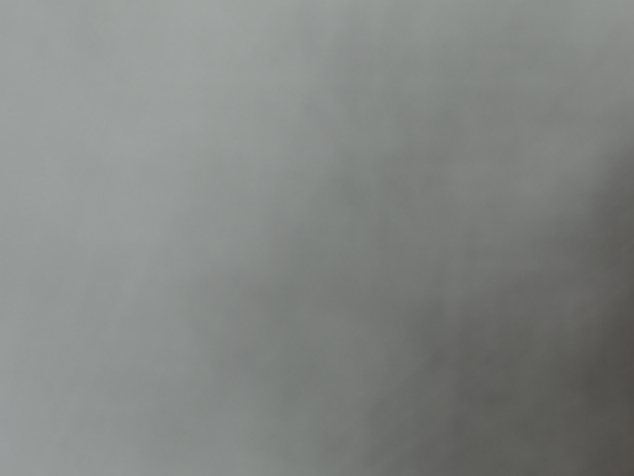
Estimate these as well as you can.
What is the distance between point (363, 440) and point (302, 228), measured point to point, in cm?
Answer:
8.0 cm
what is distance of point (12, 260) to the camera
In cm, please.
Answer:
34.2 cm
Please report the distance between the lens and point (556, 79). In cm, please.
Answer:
20.9 cm
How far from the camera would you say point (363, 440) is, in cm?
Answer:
27.9 cm
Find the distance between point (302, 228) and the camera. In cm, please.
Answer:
26.7 cm
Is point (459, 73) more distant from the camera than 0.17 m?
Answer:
yes
